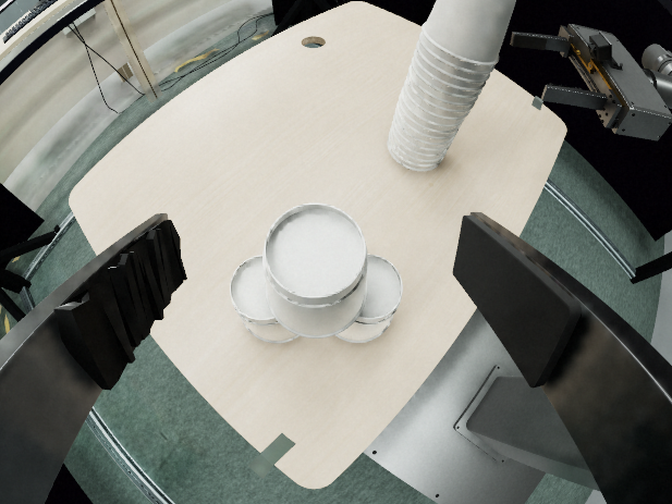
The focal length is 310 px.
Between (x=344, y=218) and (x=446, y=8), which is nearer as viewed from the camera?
(x=344, y=218)

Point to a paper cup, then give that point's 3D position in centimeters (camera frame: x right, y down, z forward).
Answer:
[305, 279], at (-1.7, 1.6, 17.7)

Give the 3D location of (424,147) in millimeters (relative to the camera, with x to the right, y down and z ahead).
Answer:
(114, -135, 377)

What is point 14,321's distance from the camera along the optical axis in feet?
3.093

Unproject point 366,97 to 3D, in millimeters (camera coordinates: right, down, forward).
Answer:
(52, -257, 474)

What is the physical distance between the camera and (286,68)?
0.494 meters

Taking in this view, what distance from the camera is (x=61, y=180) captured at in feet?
4.024

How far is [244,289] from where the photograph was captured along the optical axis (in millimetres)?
268

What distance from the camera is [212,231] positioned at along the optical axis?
37.9cm

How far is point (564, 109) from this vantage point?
4.175 feet

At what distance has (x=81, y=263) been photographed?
108.2 centimetres

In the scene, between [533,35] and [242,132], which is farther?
[242,132]

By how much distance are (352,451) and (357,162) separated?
369 mm

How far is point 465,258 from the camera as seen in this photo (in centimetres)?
8.1

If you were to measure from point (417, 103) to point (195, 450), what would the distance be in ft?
3.943

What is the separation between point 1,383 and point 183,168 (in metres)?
0.452

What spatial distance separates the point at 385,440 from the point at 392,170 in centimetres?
54.6

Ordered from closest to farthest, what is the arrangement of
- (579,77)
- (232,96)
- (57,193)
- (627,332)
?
(627,332) < (232,96) < (579,77) < (57,193)
